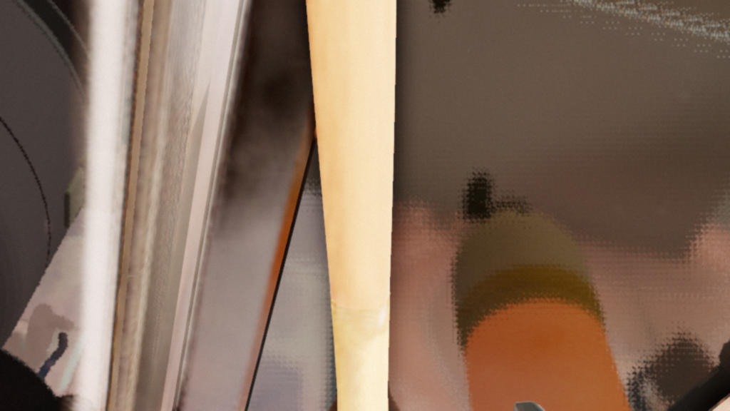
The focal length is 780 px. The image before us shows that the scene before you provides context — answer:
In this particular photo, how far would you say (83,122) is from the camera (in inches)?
5.83

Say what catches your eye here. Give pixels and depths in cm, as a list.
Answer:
- wooden spoon [363, 332]: 19.5 cm

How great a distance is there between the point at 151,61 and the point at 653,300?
0.468ft

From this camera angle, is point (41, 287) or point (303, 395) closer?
point (41, 287)

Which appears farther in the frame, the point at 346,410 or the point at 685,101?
the point at 346,410

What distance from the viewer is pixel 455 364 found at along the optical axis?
0.224m

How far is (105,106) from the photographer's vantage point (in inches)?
5.75

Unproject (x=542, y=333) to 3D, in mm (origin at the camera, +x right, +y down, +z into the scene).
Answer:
(49, 35, 216)

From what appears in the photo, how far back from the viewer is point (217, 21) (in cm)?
24.4

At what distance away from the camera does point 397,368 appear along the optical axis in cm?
22.5

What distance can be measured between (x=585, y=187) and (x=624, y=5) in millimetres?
46

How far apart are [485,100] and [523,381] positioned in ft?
0.313

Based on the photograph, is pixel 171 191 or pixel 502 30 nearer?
pixel 502 30

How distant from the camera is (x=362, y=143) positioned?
0.161 metres

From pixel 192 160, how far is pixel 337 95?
0.367ft

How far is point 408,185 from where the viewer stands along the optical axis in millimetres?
186

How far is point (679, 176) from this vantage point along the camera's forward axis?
18.4 cm

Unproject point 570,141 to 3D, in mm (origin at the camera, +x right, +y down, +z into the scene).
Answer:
(47, -15, 179)
